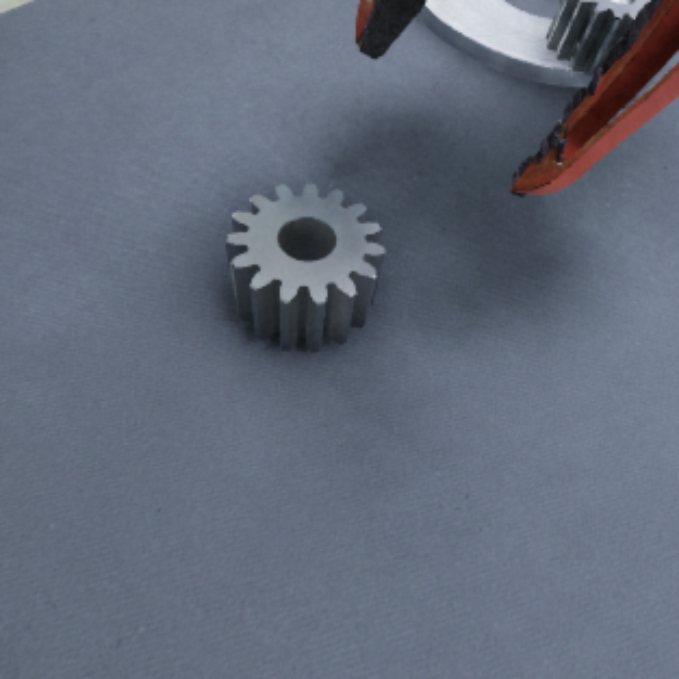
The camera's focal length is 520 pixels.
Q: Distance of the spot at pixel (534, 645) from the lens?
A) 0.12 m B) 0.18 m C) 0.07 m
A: A
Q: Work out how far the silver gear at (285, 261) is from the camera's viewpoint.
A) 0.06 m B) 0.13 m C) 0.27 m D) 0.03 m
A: B
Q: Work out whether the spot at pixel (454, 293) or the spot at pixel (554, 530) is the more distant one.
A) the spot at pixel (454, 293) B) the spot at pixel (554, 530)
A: A
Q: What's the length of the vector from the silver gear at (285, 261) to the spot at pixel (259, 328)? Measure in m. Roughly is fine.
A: 0.02 m
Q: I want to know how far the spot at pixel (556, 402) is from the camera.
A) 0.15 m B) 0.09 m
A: A
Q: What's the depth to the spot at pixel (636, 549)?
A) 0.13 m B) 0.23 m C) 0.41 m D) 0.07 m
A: A
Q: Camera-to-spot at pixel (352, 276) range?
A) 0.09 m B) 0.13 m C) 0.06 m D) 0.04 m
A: B
